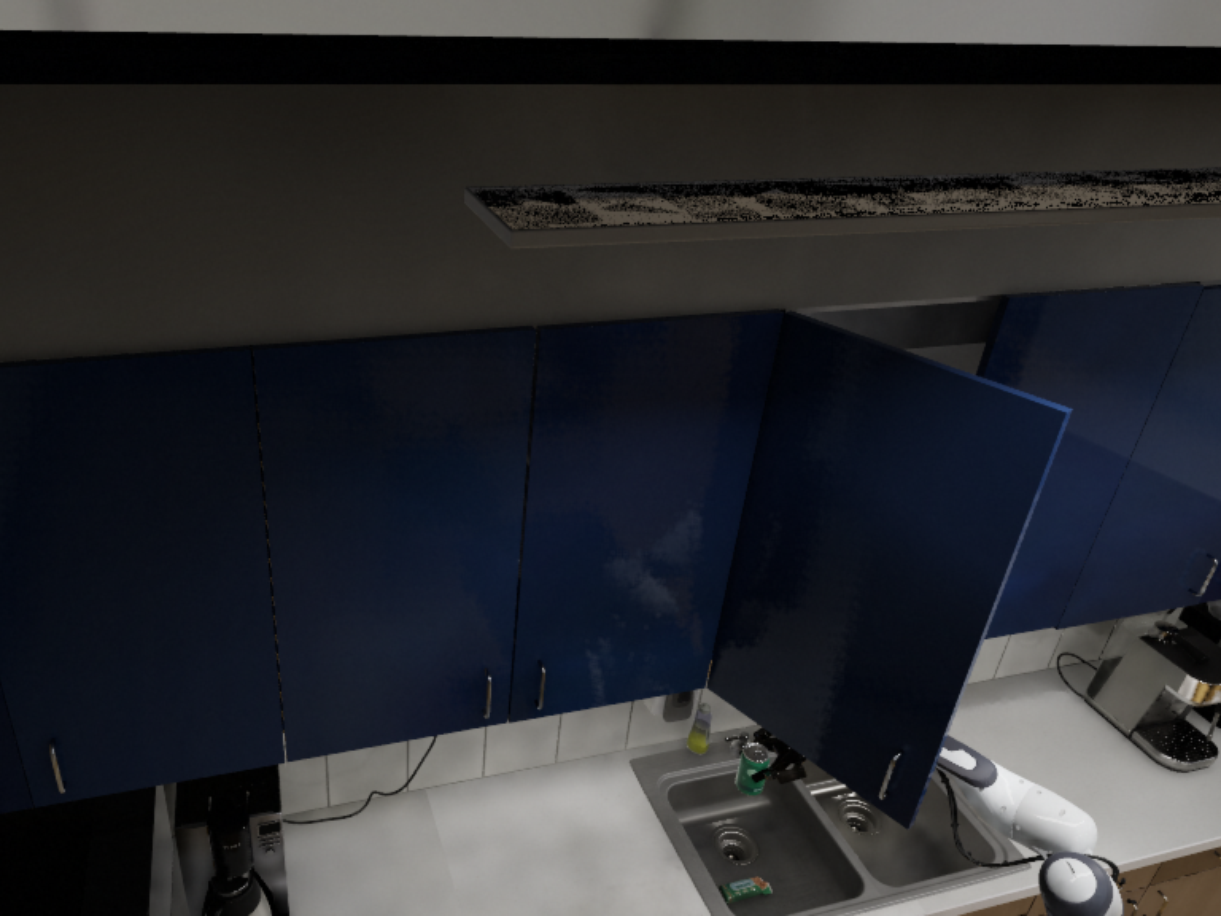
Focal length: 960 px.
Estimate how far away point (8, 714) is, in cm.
157.0
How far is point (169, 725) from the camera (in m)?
1.668
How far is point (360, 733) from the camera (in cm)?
180.2
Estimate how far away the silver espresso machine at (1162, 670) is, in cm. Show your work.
Physical size ≈ 35.4 cm
Opposite edges: (1120, 732), (1192, 628)
Size in the image = sqrt((1192 - 1120)^2 + (732 - 628)^2) = 126 px
Distance from the camera = focal length * physical size / size in the image = 960 * 35.4 / 126 = 269.7 cm
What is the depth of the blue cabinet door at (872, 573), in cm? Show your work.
Physical size ≈ 45.4 cm
Opposite edges: (740, 523), (991, 619)
Size in the image = sqrt((991 - 740)^2 + (619 - 523)^2) = 269 px
Distance from the camera = focal length * physical size / size in the image = 960 * 45.4 / 269 = 162.0 cm
